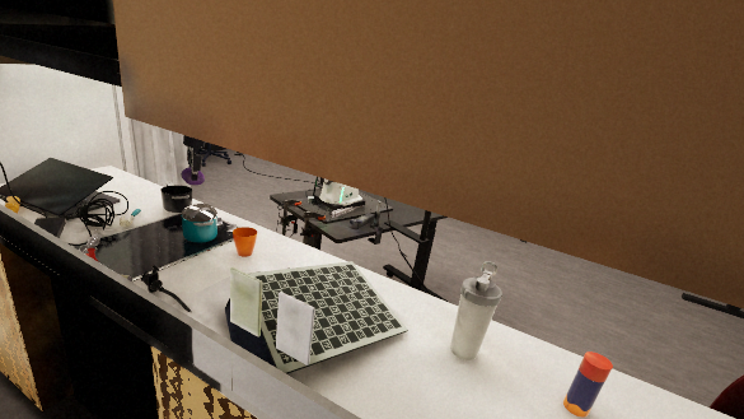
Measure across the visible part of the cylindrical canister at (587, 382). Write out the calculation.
Actual span ≈ 14.2 cm
Endpoints: (572, 413), (601, 355)
Apparent span = √((601 − 572)² + (413 − 355)²) = 65 px
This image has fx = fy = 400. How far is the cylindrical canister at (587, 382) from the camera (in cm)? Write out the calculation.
Depth = focal length × actual span / apparent span = 400 × 14.2 / 65 = 87.4 cm
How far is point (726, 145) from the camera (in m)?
0.319
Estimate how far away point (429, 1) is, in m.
0.401
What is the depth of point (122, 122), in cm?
200.7
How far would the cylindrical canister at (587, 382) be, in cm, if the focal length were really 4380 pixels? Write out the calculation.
Depth = focal length × actual span / apparent span = 4380 × 14.2 / 65 = 956.9 cm
